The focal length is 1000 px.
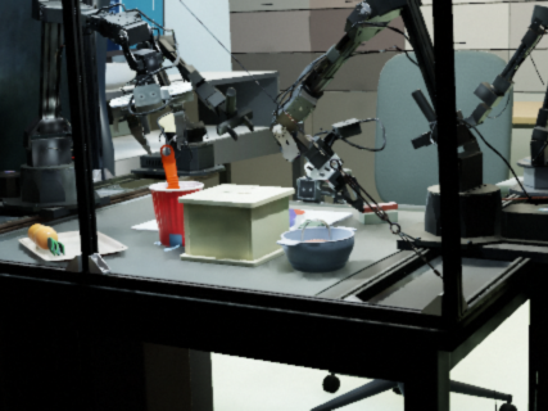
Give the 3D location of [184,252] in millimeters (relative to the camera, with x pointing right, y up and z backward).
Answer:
(-160, -83, -1778)

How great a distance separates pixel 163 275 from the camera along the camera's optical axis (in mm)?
1619

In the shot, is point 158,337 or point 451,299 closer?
point 451,299

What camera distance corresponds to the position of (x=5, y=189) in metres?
2.187

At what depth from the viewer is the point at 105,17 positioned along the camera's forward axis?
1829mm

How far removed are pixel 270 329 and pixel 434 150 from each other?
1.702 metres

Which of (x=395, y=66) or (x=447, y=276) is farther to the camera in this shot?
(x=395, y=66)

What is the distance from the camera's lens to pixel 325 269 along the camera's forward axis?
1589mm

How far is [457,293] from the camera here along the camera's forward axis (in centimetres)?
126.9

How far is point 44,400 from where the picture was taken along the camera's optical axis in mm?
2475

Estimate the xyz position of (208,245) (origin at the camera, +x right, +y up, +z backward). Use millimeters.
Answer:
(-111, -69, -1690)

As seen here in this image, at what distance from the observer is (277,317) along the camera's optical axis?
1.404 m

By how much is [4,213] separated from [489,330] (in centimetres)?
109.7

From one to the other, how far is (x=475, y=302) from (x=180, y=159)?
4.463 feet

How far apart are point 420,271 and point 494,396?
1.388 meters

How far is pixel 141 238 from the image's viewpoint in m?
1.909

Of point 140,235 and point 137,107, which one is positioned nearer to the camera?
point 137,107
